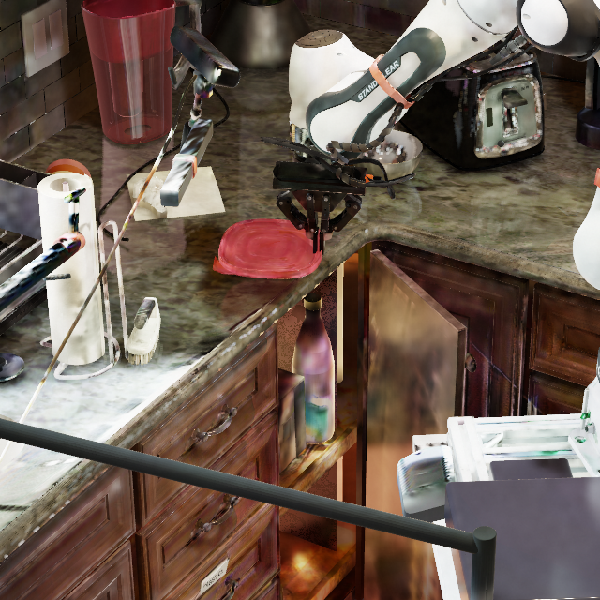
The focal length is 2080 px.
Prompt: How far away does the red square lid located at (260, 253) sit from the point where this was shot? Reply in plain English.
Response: I'd estimate 314 cm.

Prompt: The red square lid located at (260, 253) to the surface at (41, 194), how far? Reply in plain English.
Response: I'd say 42 cm.

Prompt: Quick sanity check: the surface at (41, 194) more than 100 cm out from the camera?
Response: yes

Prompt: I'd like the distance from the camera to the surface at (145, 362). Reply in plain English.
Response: Estimated at 299 cm.

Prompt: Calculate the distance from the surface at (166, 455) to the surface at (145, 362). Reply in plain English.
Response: Somewhere around 14 cm.

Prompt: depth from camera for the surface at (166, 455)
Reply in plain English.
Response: I'd say 301 cm.

